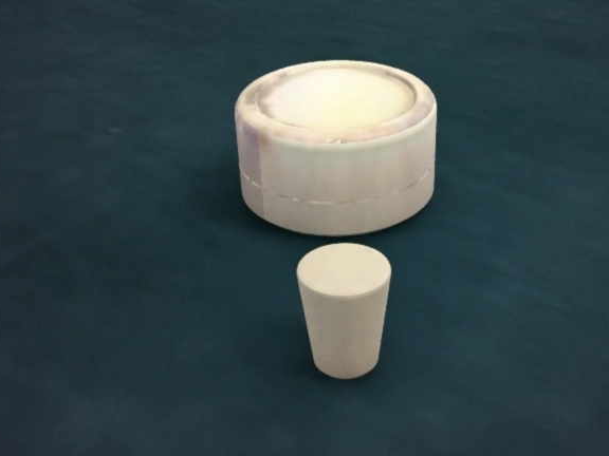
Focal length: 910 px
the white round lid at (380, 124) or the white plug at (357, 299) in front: white plug
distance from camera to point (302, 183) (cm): 25.0
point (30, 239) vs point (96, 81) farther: point (96, 81)
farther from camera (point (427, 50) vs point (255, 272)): point (427, 50)
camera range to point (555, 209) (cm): 26.7
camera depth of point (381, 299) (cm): 19.6
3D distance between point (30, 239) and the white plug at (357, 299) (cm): 11.7
